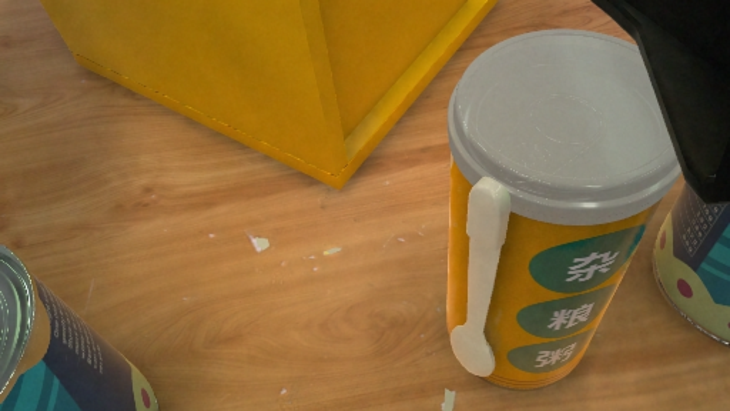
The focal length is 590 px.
Give me the range from the camera to the spot at (575,340). Use a full sentence. The spot at (575,340) is at a depth of 22.3 cm.
What's the camera depth reading for the spot at (166,39)? Use a full sentence. In this image, the depth of the spot at (166,39) is roughly 32.9 cm.
camera distance: the spot at (291,333) less than the spot at (7,346)? no
please estimate depth for the spot at (213,76)
Use a full sentence. In this image, the depth of the spot at (213,76) is roughly 32.8 cm.
I'd like to know how much farther the spot at (320,264) is than the spot at (444,381) from where the camera is. Use a full sentence. Along the optical axis, the spot at (320,264) lies beyond the spot at (444,381) by 4.4 cm.
